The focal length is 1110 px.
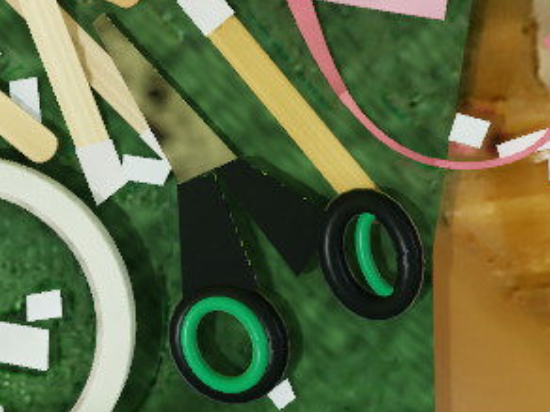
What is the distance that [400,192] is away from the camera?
12.46 inches

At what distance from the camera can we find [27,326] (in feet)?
1.041

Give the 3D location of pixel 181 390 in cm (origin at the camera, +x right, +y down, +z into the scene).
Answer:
(-2.7, 5.3, 31.9)

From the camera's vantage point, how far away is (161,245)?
0.316m

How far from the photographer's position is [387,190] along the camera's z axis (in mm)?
316

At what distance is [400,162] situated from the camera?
31.6 centimetres

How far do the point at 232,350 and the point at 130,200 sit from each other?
5.2 cm

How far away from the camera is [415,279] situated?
0.311m

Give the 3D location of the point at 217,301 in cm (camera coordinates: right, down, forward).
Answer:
(-1.6, 2.7, 30.9)

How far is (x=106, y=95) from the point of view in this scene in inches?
12.30

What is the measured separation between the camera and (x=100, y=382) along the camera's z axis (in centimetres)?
30.8

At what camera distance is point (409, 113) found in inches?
12.41

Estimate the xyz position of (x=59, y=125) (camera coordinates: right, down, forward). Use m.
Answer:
(-0.061, -0.023, 0.314)
